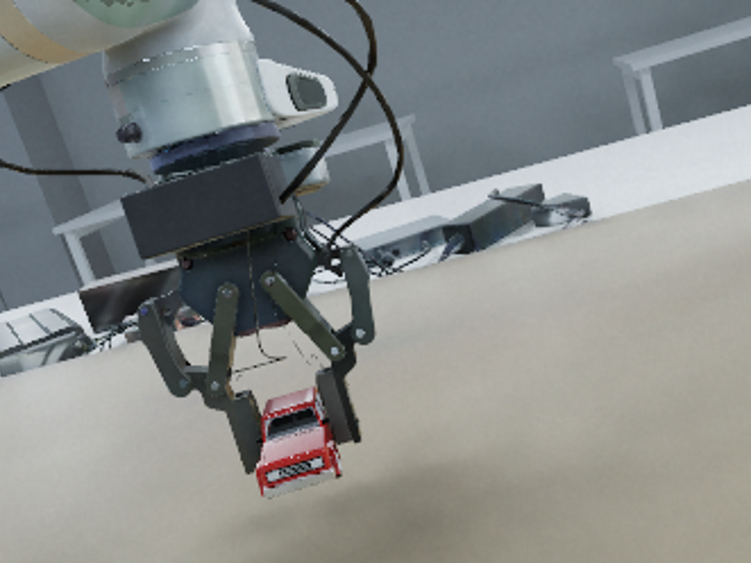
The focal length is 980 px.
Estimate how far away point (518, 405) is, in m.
0.723
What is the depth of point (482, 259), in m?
1.231
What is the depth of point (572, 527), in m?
0.529
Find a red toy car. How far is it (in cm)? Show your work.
Pixel: (296, 430)
Edge pixels: (261, 451), (328, 431)
Size in the image = √((328 − 261)² + (451 − 431)²) = 70 px
Actual size ≈ 4.1 cm
Depth = focal length × actual size / size in the image = 980 × 4.1 / 70 = 57.4 cm
